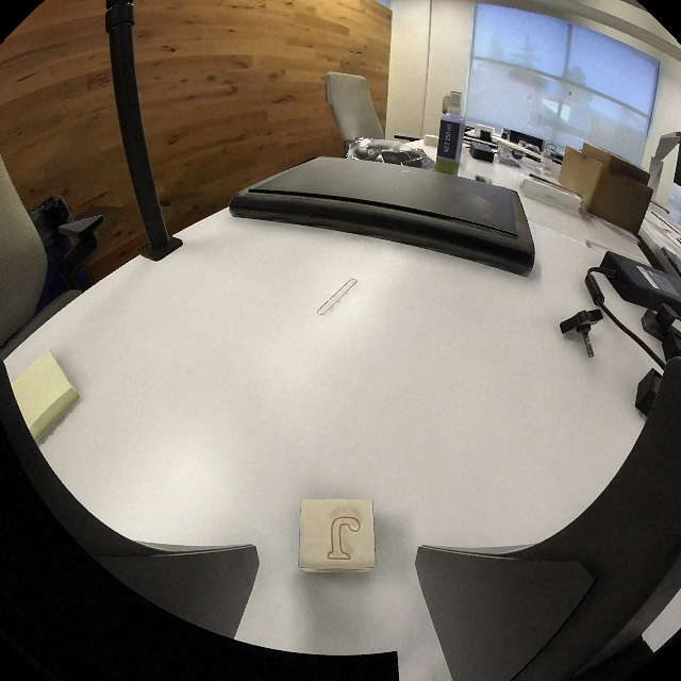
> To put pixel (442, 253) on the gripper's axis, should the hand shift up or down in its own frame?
It's up.
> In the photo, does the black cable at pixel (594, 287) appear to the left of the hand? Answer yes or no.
No
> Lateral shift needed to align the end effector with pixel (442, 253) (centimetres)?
My estimate is 11.2 centimetres right.
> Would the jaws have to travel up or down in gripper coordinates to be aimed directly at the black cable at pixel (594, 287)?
It's up.
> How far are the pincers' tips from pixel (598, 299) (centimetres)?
It measures 34.2 centimetres.
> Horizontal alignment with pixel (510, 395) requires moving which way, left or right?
Right for pixel (510, 395).
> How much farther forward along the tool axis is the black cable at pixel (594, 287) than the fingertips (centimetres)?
It's 18.2 centimetres.
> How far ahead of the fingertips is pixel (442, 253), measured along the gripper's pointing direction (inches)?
Still 9.5 inches.
